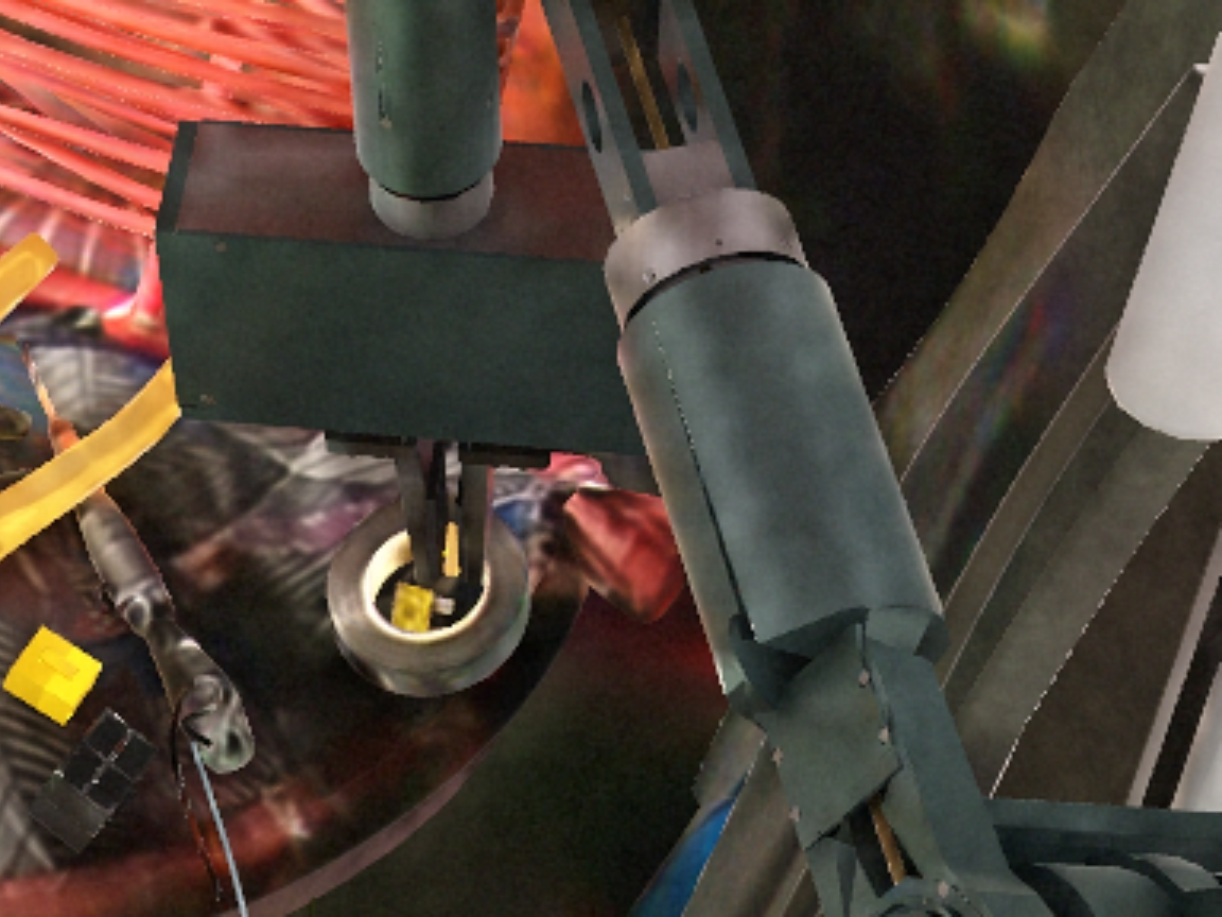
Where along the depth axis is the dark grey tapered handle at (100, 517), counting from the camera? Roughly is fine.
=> Around 138 centimeters.
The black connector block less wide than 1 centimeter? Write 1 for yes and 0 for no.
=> 0
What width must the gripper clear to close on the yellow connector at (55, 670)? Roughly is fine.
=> About 2 centimeters, judging by the image.
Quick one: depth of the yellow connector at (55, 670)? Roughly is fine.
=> Around 134 centimeters.
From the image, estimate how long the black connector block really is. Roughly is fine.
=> around 4 centimeters
